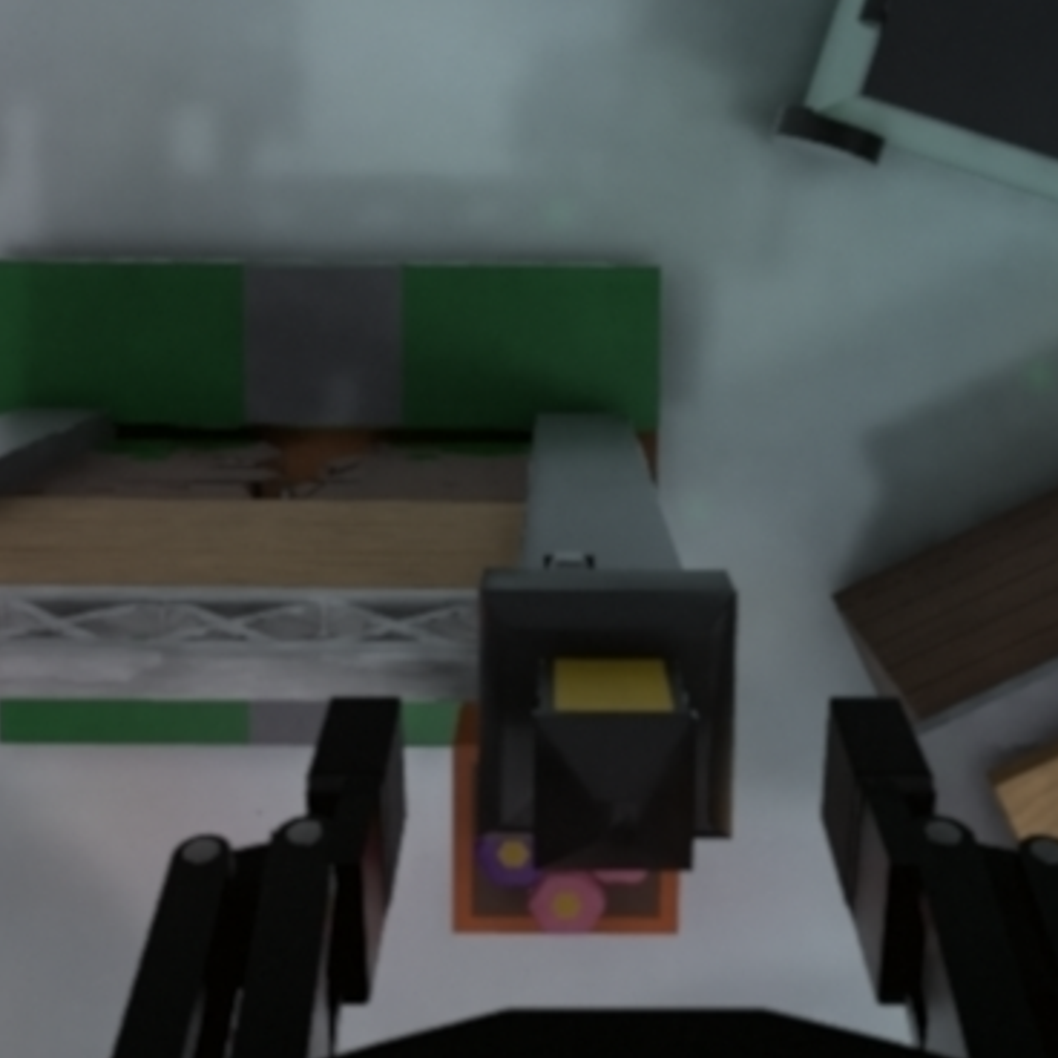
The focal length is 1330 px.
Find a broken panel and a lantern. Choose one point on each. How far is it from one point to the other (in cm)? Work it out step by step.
Broken panel: pixel (205, 481), depth: about 32.1 cm
Lantern: pixel (596, 740), depth: about 15.2 cm
Offset across the image: about 9.2 cm
Depth offset = 32.1 - 15.2 = 16.9 cm
Straight-line distance = sqrt(offset across the image^2 + depth offset^2) = sqrt(9.2^2 + 16.9^2) = 19.2 cm
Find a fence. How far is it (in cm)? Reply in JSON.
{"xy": [202, 378], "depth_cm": 37.3}
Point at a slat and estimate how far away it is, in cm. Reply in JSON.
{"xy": [53, 541], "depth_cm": 25.9}
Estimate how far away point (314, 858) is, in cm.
13.6
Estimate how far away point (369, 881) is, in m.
0.14
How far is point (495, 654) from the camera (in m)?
0.18
